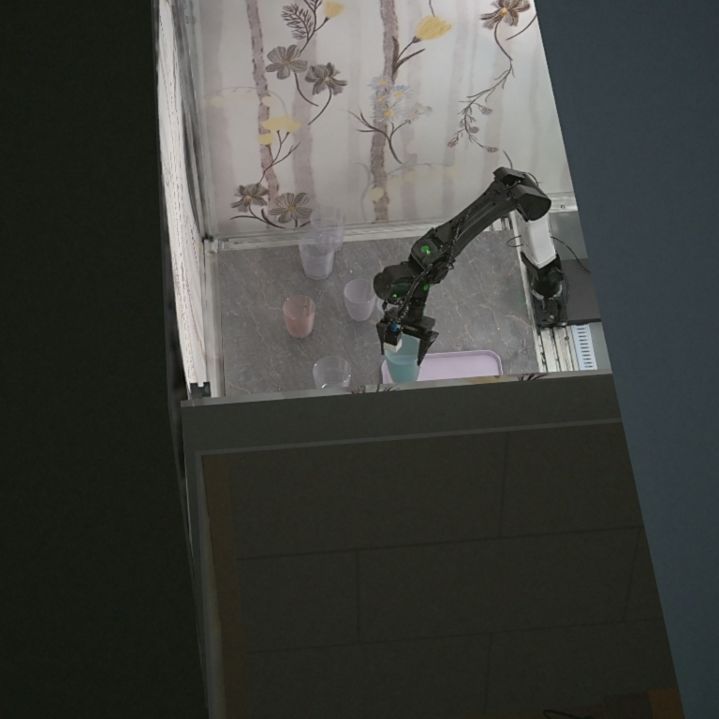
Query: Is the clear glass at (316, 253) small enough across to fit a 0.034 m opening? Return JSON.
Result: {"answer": false}
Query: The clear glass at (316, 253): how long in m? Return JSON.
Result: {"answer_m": 0.1}
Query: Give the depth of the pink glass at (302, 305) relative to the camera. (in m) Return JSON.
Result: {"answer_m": 4.7}
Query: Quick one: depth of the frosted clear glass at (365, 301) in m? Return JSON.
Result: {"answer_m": 4.7}
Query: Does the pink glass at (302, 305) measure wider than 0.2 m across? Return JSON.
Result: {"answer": false}
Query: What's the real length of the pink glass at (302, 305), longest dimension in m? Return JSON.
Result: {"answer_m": 0.1}
